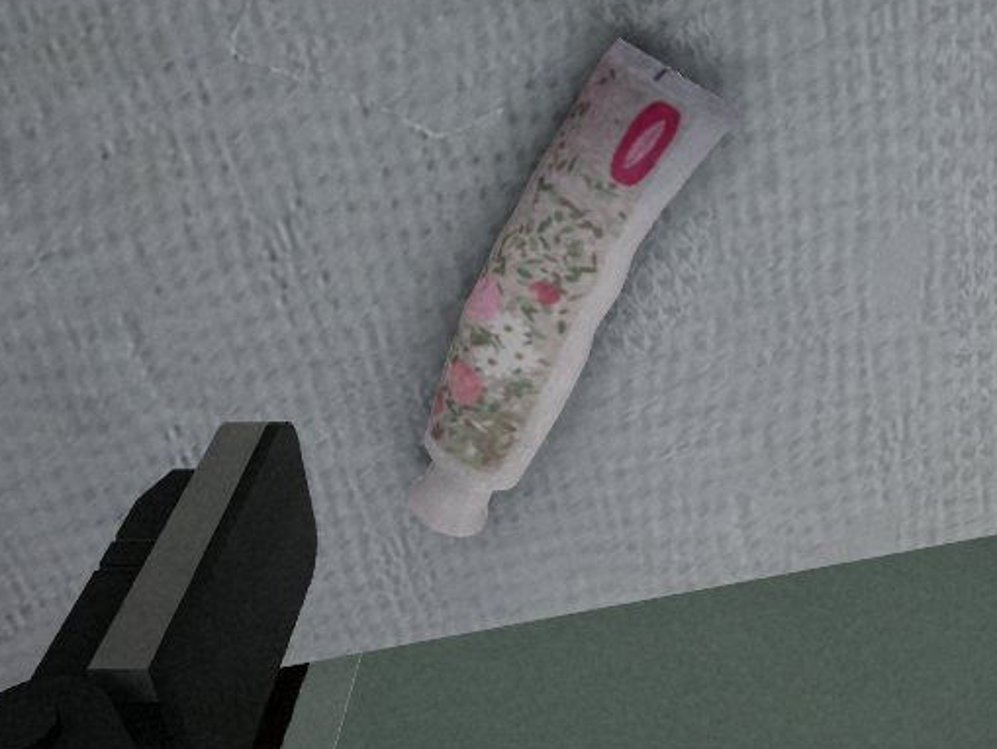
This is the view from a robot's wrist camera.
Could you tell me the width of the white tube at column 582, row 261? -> Roughly 0.044 meters.
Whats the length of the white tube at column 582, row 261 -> 0.161 meters or so.
